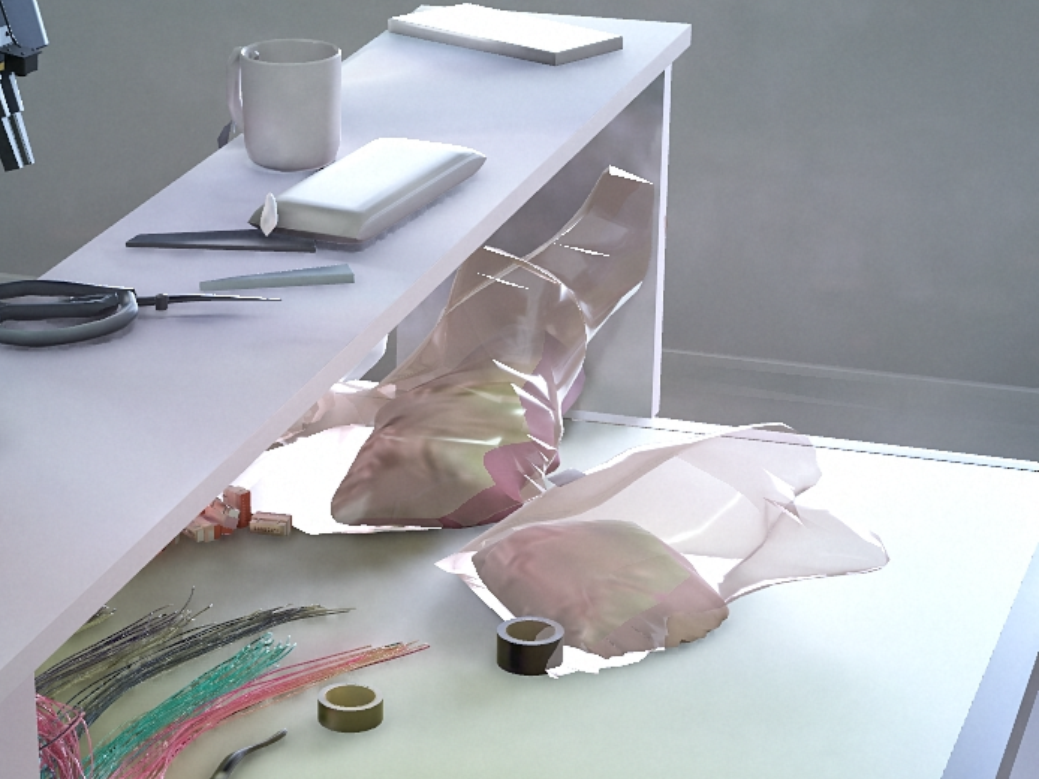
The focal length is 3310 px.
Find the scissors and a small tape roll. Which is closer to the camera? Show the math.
Scissors: at (107, 301), depth ~ 212.5 cm
Small tape roll: at (339, 703), depth ~ 242.3 cm
Compare the depths: 212.5 < 242.3
Closer to the camera: scissors
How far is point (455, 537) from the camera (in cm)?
272.1
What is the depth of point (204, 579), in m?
2.637
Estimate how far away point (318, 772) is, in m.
2.331
